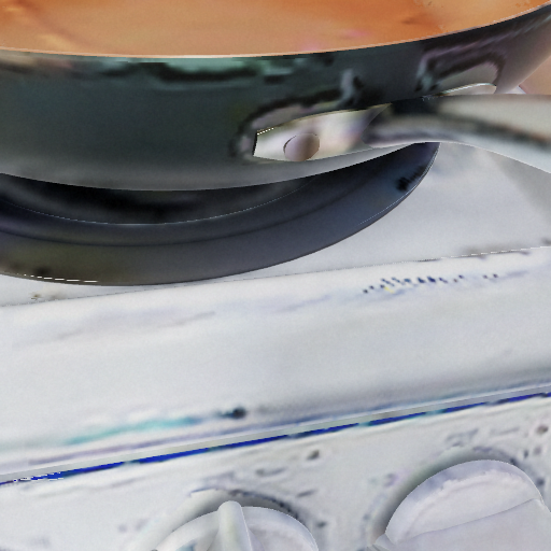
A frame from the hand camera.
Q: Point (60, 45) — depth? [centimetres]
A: 23
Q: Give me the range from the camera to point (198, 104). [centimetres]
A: 12
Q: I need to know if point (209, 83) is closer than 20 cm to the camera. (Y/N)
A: Y
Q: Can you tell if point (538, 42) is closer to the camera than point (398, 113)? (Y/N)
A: N
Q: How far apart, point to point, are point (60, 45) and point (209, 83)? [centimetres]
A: 14
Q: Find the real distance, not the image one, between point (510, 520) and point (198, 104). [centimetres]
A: 14
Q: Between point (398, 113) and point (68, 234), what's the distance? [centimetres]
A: 11
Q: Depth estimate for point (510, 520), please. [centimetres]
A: 18
